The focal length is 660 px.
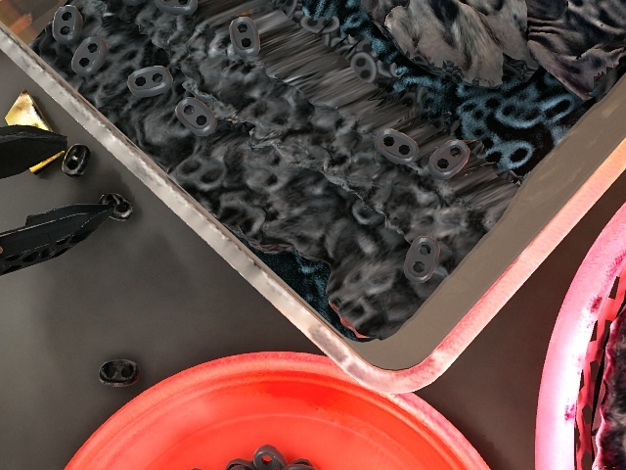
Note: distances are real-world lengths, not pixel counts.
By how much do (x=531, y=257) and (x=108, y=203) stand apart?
0.26 meters

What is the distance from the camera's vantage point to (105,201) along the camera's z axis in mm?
389

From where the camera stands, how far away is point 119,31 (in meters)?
0.34

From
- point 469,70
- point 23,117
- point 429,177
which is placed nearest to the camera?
point 429,177

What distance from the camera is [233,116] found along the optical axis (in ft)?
1.03

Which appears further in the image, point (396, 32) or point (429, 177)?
point (396, 32)

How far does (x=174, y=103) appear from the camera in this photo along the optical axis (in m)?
0.33

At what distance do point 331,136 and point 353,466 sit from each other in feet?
0.54

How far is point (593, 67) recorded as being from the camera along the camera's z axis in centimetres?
31.9

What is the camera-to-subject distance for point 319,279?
0.32 meters

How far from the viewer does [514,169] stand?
12.75 inches

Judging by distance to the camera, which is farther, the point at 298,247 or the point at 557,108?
the point at 557,108

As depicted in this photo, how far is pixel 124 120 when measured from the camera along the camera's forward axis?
320 mm

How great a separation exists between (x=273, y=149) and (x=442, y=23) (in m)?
0.11

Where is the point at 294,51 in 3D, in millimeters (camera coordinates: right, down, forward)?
(-9, -94, 338)

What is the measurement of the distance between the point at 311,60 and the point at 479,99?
0.291ft

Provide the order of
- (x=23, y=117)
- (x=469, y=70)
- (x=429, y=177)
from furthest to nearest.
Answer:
(x=23, y=117) > (x=469, y=70) > (x=429, y=177)

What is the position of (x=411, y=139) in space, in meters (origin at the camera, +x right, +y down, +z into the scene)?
(0.046, -0.045, 0.308)

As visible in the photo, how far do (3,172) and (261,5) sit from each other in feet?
0.55

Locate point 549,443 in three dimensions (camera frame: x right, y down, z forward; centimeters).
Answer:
(8.7, 7.6, 24.1)

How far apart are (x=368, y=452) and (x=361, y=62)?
0.666 ft

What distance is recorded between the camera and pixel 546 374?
25.3 cm

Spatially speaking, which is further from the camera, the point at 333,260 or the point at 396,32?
the point at 396,32
